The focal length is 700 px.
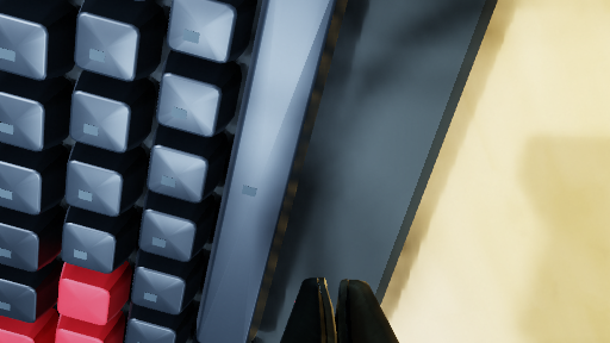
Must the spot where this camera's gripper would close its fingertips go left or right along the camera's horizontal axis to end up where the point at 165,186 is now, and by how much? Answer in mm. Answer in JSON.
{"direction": "left", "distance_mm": 38}

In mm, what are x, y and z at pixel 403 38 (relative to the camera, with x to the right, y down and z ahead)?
(23, -31, 164)

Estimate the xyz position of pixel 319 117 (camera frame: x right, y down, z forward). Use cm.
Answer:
(0.4, -1.4, 17.6)

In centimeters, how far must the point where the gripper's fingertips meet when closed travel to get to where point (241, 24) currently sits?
7.4

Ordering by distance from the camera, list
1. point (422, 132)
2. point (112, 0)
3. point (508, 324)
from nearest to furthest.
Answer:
point (112, 0)
point (422, 132)
point (508, 324)

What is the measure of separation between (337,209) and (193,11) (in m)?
0.068

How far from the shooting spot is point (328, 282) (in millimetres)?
203

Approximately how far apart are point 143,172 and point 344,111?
55 millimetres

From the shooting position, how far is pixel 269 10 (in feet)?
0.490

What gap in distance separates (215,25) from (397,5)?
4.2 cm

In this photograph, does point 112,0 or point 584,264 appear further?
point 584,264

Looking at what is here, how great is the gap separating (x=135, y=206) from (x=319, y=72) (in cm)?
6.9

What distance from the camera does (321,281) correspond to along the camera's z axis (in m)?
0.102

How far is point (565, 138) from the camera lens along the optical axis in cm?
19.2

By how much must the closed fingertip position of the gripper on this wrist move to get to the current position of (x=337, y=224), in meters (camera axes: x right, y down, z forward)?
(0.005, -0.007, 0.086)

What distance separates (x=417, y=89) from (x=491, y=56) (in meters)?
0.026

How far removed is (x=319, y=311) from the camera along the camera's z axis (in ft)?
0.309

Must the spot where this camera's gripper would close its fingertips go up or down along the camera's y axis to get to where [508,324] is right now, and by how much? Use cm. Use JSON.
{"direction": "down", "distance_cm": 2.8}

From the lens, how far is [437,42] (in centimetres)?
16.4

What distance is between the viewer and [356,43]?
6.52 inches

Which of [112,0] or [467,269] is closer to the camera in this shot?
[112,0]

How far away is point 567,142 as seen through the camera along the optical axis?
0.192m

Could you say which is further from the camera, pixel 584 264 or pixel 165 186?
pixel 584 264

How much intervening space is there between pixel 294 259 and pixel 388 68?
63 mm

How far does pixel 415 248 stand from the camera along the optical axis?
0.216 meters

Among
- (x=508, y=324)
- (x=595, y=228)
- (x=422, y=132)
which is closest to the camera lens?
(x=422, y=132)

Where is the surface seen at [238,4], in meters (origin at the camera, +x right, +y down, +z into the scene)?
(-0.014, -0.036, 0.150)
